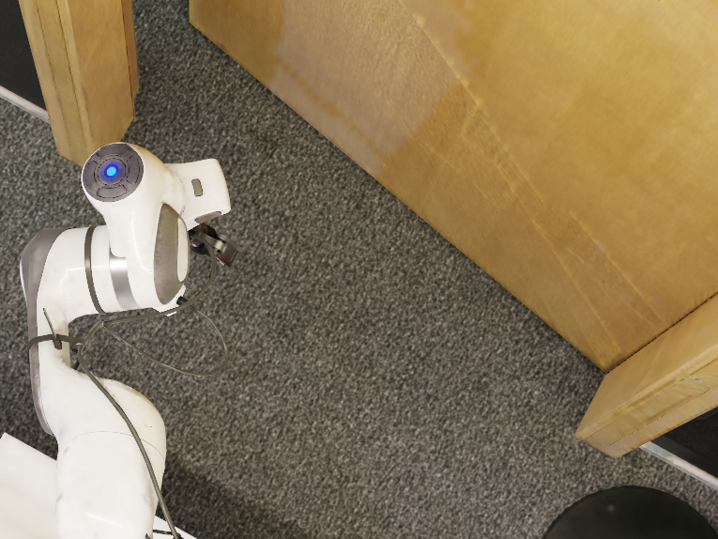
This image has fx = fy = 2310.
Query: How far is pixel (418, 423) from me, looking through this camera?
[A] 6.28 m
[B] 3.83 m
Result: [B]
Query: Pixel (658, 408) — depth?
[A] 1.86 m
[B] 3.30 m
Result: [B]
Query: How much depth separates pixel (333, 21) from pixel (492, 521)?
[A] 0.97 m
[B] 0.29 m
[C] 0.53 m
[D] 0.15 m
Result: [C]
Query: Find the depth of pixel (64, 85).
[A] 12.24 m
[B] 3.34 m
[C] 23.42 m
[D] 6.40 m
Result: [B]
